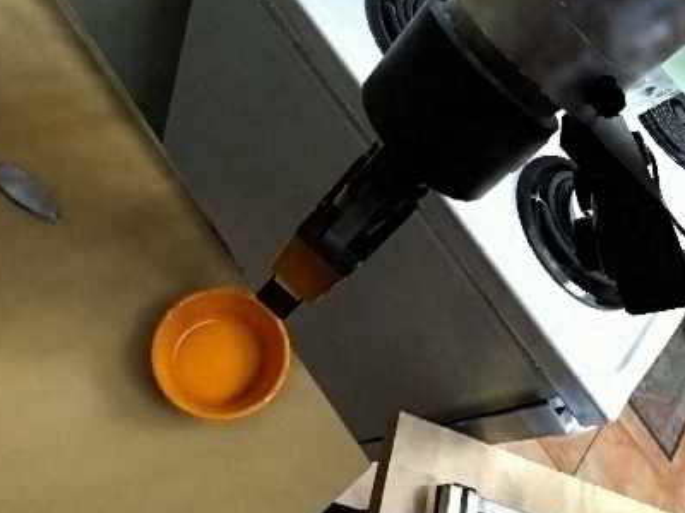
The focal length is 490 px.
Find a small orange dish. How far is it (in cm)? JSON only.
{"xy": [220, 336], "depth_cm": 30.6}
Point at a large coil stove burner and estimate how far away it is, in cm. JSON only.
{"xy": [667, 113], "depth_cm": 76.9}
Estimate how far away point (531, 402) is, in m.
0.501
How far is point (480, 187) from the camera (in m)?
0.202
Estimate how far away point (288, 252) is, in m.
0.202
